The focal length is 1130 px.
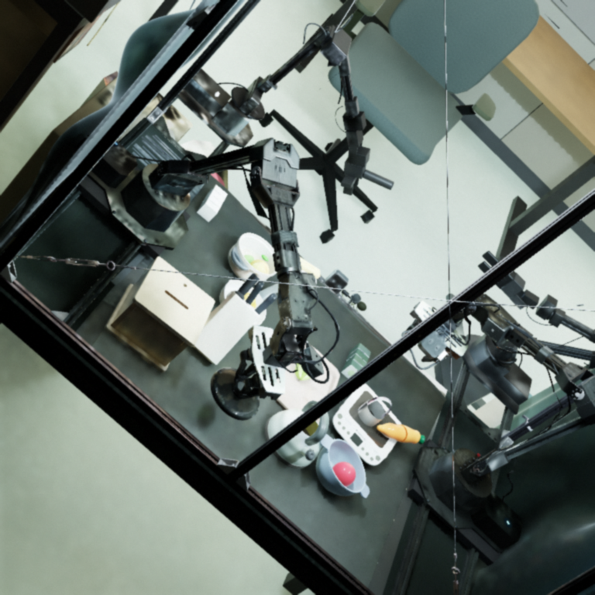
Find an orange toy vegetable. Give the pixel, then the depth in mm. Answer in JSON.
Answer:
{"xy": [404, 431], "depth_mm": 2526}

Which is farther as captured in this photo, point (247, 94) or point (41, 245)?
point (247, 94)

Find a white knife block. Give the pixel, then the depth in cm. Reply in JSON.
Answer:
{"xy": [226, 323], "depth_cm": 230.7}

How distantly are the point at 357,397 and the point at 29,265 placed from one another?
2.648 feet

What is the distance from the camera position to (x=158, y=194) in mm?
2364

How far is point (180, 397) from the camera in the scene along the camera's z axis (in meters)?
2.230

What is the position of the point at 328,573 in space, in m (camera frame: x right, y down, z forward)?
(0.062, 0.544, 2.222)

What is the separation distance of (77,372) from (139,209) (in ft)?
1.300

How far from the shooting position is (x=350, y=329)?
2.744 m

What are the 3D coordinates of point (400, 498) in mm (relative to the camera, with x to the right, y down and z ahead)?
(229, 445, 2497)

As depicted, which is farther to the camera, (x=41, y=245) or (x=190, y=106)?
(x=190, y=106)

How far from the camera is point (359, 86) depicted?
3.930 meters

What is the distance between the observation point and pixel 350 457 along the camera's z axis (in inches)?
94.61

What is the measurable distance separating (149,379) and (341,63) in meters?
0.960

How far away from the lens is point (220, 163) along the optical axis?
224.4cm

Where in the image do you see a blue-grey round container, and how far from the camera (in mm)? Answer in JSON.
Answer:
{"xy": [342, 448], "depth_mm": 2397}

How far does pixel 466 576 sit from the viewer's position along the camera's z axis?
2.463 meters

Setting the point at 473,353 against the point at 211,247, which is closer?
the point at 211,247

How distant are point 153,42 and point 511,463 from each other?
4.368ft

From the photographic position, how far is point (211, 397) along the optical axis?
7.501 feet
